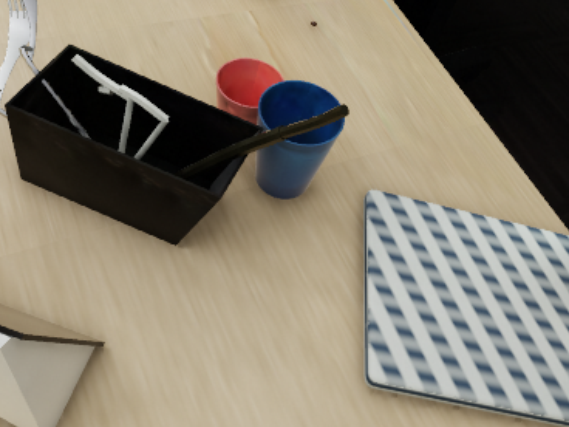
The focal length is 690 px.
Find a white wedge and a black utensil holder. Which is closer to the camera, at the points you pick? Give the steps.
White wedge: pixel (10, 375), depth ≈ 47.6 cm
Black utensil holder: pixel (101, 119), depth ≈ 73.8 cm
Depths: 47.6 < 73.8
Closer: white wedge
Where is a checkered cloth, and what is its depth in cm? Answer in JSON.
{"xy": [480, 317], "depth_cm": 71.9}
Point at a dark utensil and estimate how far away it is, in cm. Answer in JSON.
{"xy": [302, 126], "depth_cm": 59.8}
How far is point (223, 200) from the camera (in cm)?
74.8
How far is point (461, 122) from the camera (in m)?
0.94
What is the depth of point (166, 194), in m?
0.64
